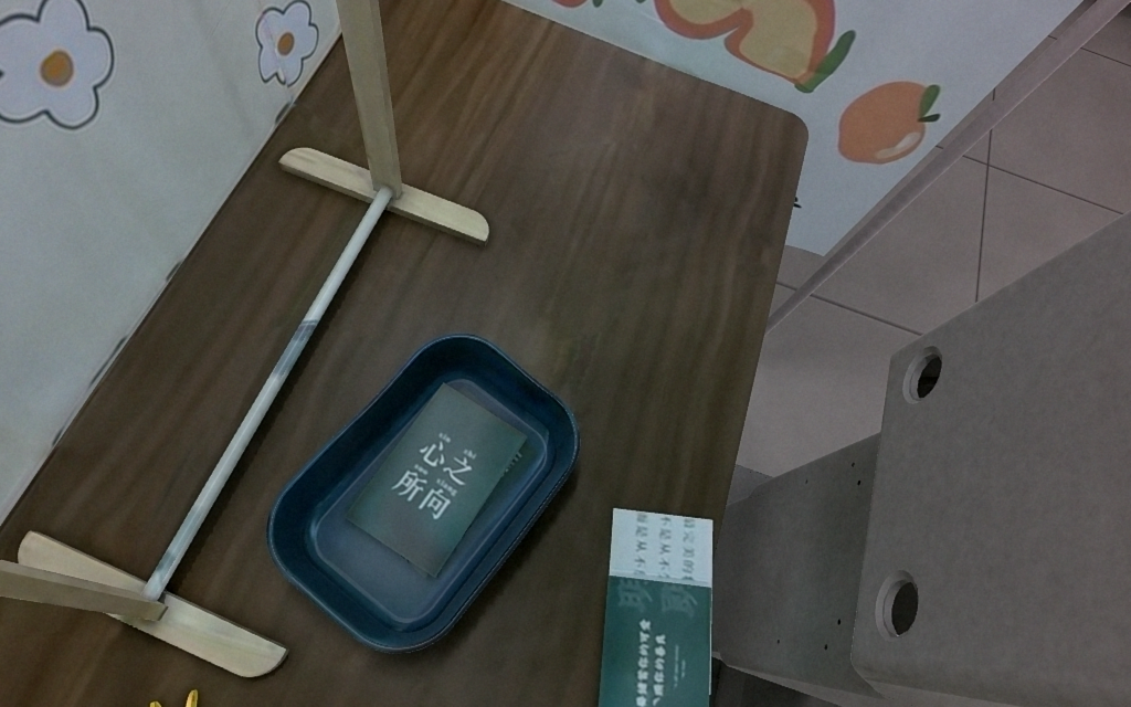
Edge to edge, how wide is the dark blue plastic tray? It's about 6.7 inches across.
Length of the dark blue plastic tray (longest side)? 9.7 inches or so.
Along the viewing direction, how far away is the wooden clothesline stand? I'd estimate 20.4 inches.
